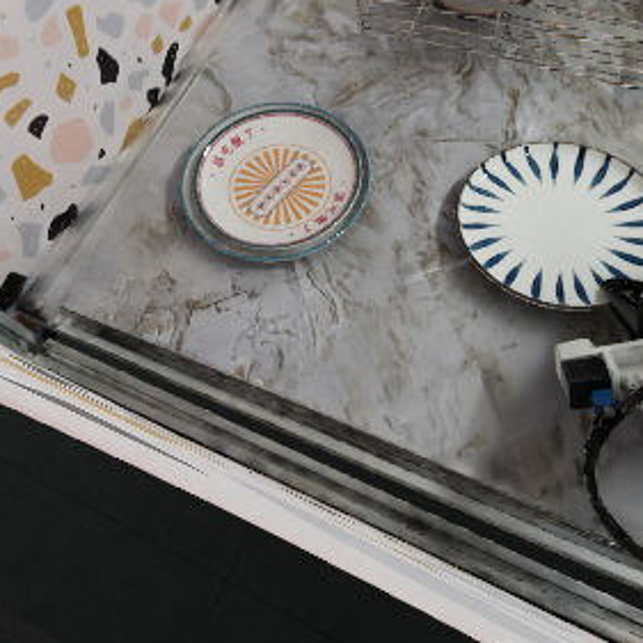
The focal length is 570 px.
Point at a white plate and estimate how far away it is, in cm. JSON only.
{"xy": [310, 172], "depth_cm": 61.9}
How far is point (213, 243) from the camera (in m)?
0.58
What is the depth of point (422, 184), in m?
0.62
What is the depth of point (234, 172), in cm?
62.8
